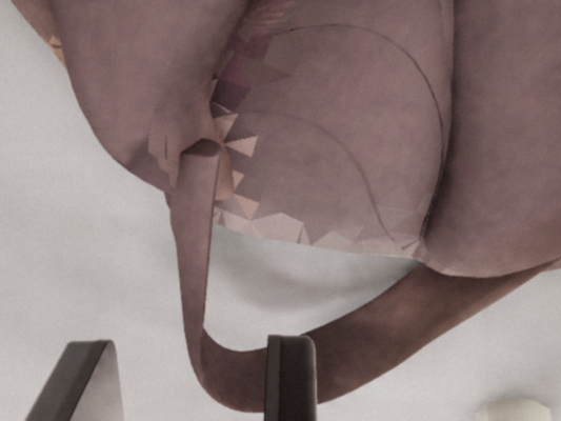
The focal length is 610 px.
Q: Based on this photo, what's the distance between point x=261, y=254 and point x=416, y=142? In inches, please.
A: 2.1 inches
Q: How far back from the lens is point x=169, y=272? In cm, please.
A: 15.0 centimetres
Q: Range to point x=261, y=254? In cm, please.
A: 14.1 centimetres
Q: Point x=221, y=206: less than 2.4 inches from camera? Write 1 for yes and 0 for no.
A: 0
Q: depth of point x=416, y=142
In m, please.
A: 0.098 metres
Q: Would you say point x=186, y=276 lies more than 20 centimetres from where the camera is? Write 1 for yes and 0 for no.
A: 0
